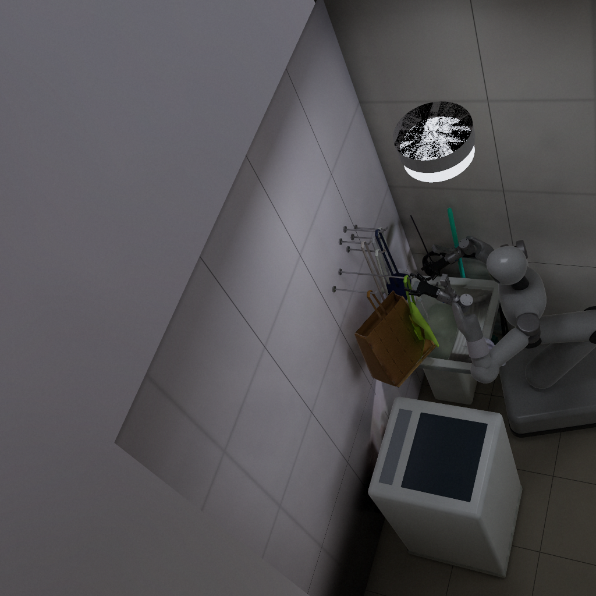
Question: For this image, determine the depth of the washing machine near (437, 481). Give it in feet.
Answer: Depth: 11.7 feet.

Question: Quick one: depth of the brown bag near (393, 347), in feet?
Answer: It's 12.3 feet away.

Question: The green cloth near (415, 318) is how far from the washing machine near (437, 481), in feet?
Answer: Looks like 2.5 feet.

Question: Tell me how far into the scene point (394, 369) sits, measured from the camera. Give it in feet.
Answer: About 12.4 feet from the camera.

Question: From where this photo was taken, how far away is the green cloth near (415, 318), in feet?
Answer: The green cloth near (415, 318) sits about 12.3 feet away.

Question: Along the viewing direction, how far away is point (552, 374), in feet?
Answer: Estimated at 13.9 feet.

